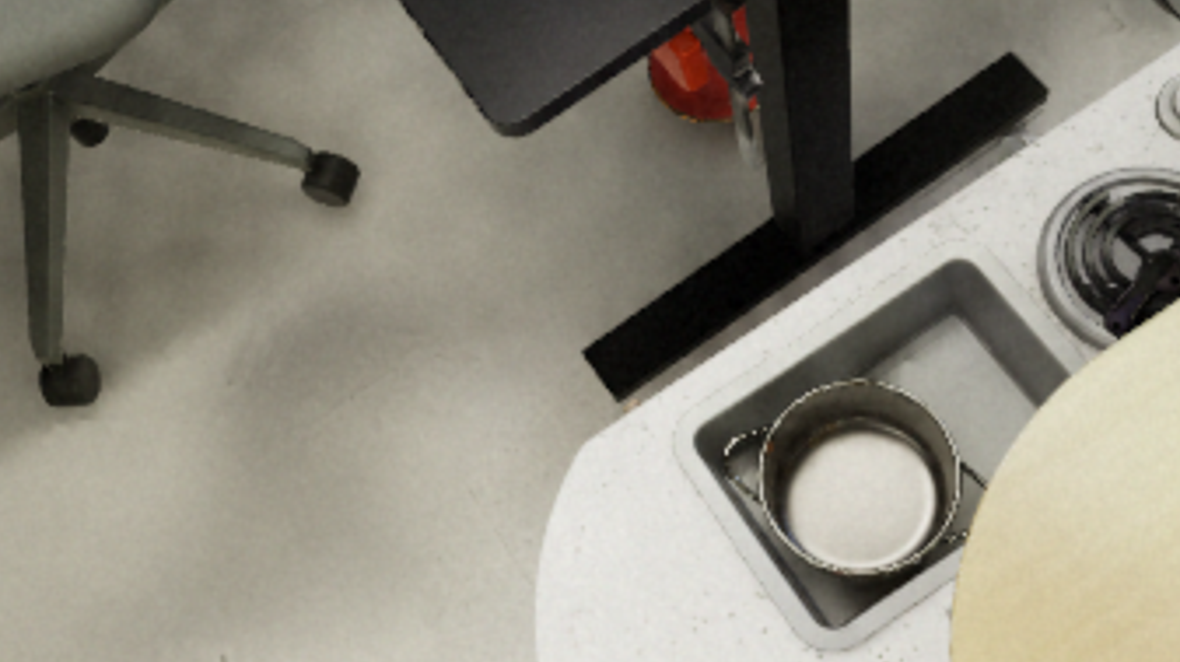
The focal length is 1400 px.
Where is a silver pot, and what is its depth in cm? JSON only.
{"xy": [842, 457], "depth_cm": 97.5}
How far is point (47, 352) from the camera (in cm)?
159.2
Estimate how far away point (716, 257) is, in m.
1.557
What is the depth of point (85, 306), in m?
1.720
